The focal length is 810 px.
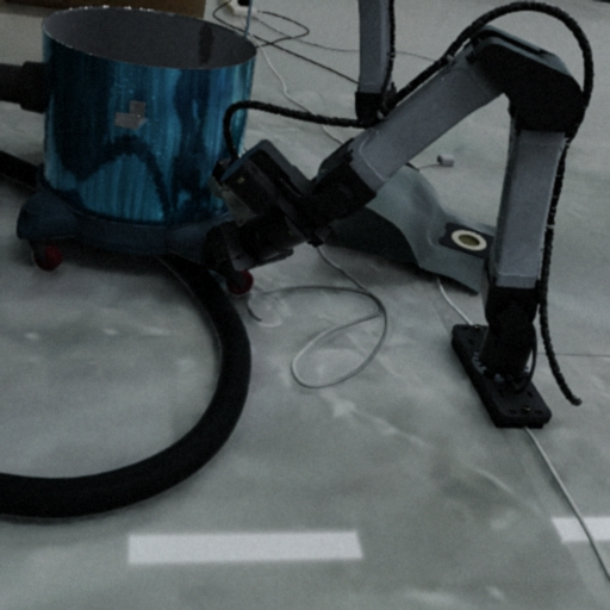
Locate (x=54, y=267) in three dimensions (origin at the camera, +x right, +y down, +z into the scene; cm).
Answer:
(-34.9, -5.2, 112.4)

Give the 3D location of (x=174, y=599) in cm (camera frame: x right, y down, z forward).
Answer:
(-11.6, 26.1, 71.7)

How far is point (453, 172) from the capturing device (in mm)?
1734

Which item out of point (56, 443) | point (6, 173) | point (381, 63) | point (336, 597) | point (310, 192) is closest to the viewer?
point (336, 597)

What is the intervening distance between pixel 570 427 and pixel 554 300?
333 mm

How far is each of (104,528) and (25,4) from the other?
6.445 feet

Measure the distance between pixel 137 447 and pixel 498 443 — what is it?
428 millimetres

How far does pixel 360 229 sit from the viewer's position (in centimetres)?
129.3

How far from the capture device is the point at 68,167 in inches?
42.84

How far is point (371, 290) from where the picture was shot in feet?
4.08

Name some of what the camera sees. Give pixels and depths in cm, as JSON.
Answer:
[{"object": "black vacuum hose", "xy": [31, 491], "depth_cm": 74.8}]

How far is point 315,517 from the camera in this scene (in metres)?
0.83

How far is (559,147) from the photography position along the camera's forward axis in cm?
87.8

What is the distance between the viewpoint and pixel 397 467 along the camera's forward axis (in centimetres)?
91.2

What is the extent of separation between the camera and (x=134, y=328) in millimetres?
1056

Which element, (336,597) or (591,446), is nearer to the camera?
(336,597)

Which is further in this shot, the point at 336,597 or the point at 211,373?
the point at 211,373

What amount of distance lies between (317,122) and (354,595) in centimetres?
50.4
